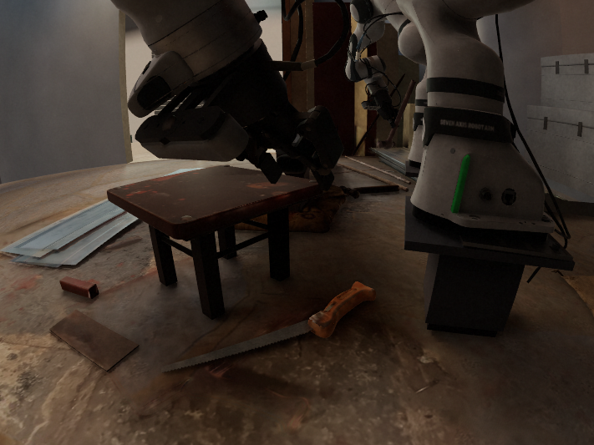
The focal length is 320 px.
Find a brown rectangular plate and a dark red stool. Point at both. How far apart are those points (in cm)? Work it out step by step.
Brown rectangular plate: at (73, 329), depth ~ 45.8 cm
Dark red stool: at (182, 211), depth ~ 40.1 cm
Difference across the image ~ 30.3 cm
Depth difference = 45.8 - 40.1 = 5.7 cm
Distance = sqrt(difference across the image**2 + depth difference**2) = sqrt(30.3**2 + 5.7**2) = 30.8 cm
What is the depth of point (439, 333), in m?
0.453
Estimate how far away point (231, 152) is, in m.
0.212
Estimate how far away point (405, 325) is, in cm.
48.0
